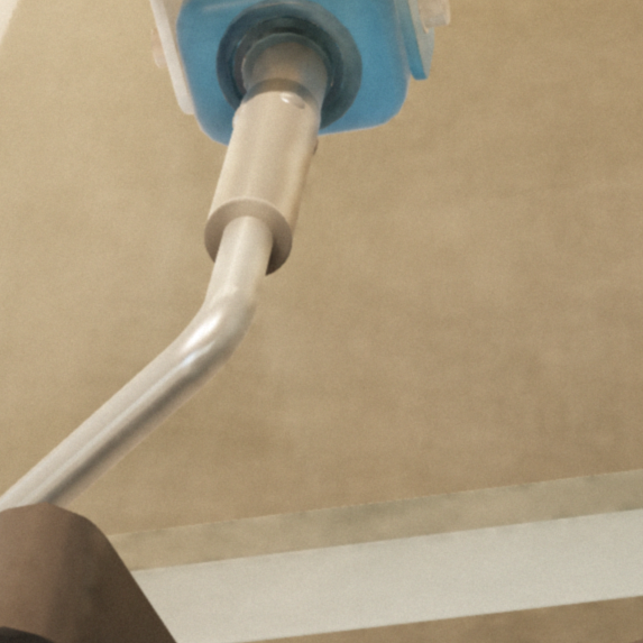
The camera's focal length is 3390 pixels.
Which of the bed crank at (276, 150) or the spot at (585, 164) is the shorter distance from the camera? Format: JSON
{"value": "bed crank at (276, 150)"}
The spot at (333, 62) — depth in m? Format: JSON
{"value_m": 0.83}
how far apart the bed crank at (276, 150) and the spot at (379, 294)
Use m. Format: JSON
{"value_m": 0.90}
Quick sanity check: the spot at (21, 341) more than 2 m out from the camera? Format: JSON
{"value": false}
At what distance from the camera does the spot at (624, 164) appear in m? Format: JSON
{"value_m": 1.74}
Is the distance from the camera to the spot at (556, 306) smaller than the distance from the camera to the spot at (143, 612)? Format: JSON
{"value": false}
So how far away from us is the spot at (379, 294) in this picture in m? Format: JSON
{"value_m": 1.66}
